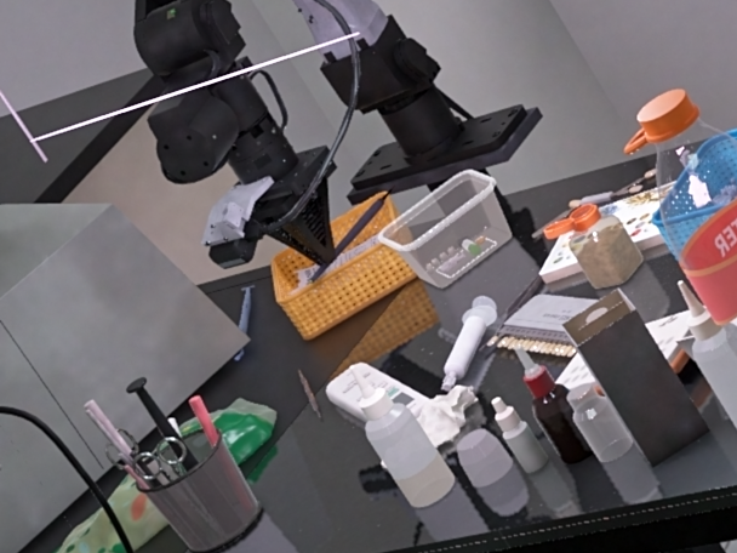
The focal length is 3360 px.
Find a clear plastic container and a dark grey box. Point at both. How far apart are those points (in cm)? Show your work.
Clear plastic container: at (439, 235), depth ~ 303.9 cm
Dark grey box: at (635, 389), depth ~ 250.0 cm
Offset across the image ~ 18.8 cm
Depth offset = 303.9 - 250.0 = 53.9 cm
Distance = sqrt(offset across the image**2 + depth offset**2) = sqrt(18.8**2 + 53.9**2) = 57.1 cm
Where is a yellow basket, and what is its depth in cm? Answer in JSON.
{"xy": [310, 313], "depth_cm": 311.9}
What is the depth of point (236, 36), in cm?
302.1
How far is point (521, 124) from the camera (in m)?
3.287
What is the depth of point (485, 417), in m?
2.764
